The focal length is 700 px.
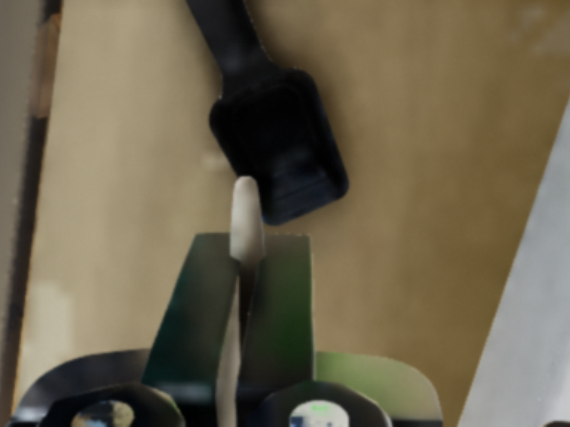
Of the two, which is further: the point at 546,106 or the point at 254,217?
the point at 546,106

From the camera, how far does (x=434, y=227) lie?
1.063 feet

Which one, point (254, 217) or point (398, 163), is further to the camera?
point (398, 163)

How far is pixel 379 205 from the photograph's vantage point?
0.319m

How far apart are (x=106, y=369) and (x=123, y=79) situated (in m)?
0.241

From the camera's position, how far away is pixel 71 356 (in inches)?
13.11

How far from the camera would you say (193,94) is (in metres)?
0.298

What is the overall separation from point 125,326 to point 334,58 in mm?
157

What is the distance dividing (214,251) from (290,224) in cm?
23.1

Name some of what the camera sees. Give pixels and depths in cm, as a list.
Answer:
- black utensil (285, 169): 29.9 cm

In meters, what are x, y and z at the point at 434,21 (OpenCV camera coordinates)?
(0.064, -0.082, 0.295)

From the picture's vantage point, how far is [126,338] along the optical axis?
332 millimetres

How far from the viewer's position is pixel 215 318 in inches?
2.91

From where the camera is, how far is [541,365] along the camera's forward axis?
0.162 m

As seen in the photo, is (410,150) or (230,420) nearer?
(230,420)

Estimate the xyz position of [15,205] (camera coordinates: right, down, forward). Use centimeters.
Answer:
(-11.1, -0.3, 28.9)

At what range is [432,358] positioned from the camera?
0.346 m
